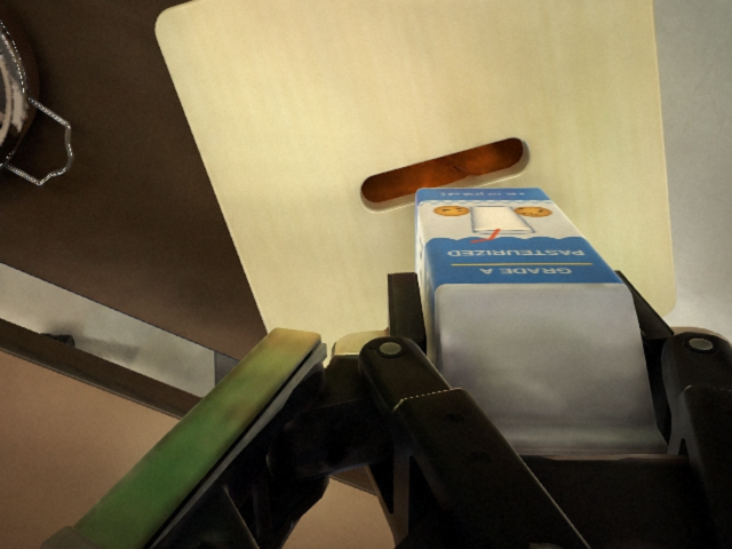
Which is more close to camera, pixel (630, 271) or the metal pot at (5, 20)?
pixel (630, 271)
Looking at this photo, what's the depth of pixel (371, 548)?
26.9 cm
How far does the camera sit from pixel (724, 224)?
111.9 cm
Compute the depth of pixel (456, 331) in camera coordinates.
12.8 cm
